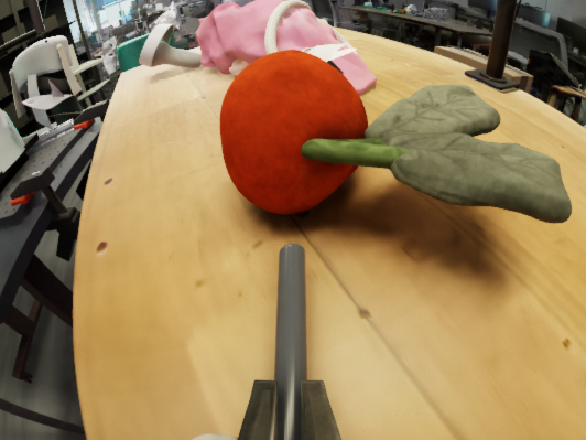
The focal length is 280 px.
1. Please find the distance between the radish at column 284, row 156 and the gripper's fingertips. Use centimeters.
9.5
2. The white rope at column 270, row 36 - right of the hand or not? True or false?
false
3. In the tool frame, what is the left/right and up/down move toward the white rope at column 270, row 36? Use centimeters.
left: 2.6, up: 27.8
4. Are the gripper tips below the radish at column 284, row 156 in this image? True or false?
true
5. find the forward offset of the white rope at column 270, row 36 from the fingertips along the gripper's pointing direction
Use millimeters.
174
